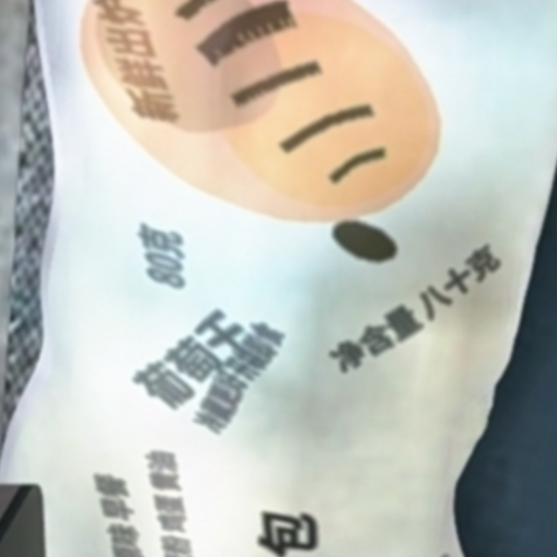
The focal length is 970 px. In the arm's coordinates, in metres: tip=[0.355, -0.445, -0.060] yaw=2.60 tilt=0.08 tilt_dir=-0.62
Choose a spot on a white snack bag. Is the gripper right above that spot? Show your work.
White snack bag: at (311, 260)
Spot straight below the gripper: (354, 428)
Offset right in the picture ≈ -0.007 m
Offset up in the picture ≈ 0.029 m
Picture right, in the arm's axes = (cos(yaw), sin(yaw)) = (cos(2.60), sin(2.60)) = (-0.857, 0.516)
Picture up, in the arm's axes = (-sin(yaw), cos(yaw)) = (-0.516, -0.857)
Move = offset right × picture right + offset up × picture up = -0.007 × (-0.857, 0.516) + 0.029 × (-0.516, -0.857) = (-0.009, -0.028) m
Goal = tip + move = (0.355, -0.445) + (-0.009, -0.028) = (0.346, -0.473) m
Distance to move = √((-0.009)² + (-0.028)²) = 0.029 m
Lined up (within 0.02 m)? 0.029 ≥ 0.02, so no
